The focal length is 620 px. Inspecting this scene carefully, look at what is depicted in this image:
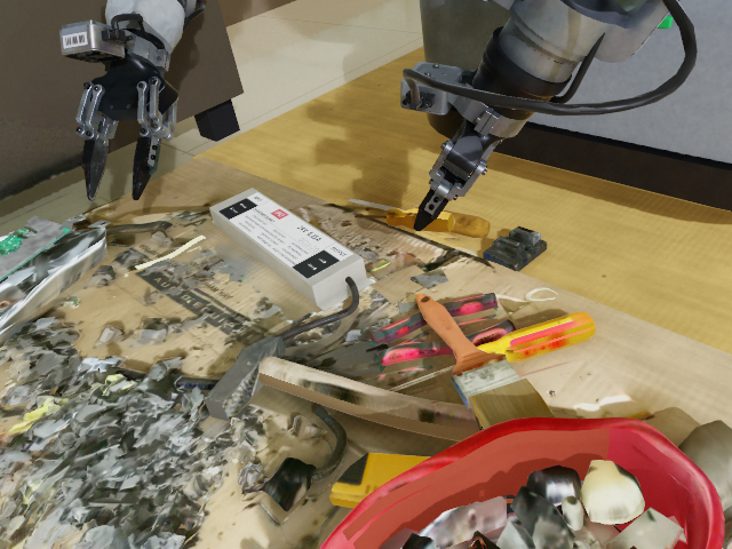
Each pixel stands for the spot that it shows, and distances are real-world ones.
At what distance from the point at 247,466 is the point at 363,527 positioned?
0.16 metres

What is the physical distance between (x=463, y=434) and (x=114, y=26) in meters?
0.47

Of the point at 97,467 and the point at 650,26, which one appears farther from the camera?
the point at 97,467

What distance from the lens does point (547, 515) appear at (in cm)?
33.4

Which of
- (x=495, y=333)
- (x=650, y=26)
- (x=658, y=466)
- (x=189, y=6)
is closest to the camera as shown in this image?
(x=658, y=466)

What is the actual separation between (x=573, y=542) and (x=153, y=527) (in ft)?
0.95

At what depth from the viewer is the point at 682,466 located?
0.33 metres

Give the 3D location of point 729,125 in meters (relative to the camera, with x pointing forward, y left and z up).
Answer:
(0.535, -0.313, 0.129)

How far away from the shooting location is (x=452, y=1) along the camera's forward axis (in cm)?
68.1

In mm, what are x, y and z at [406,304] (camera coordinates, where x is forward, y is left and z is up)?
(597, -39, -29)

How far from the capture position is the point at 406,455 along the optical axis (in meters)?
0.44

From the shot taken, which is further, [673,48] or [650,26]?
[673,48]

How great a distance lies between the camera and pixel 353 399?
0.48 metres

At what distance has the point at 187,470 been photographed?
480 mm

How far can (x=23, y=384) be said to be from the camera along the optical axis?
58.8cm

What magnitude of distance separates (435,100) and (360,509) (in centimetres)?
32.4

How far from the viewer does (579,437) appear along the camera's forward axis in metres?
0.37
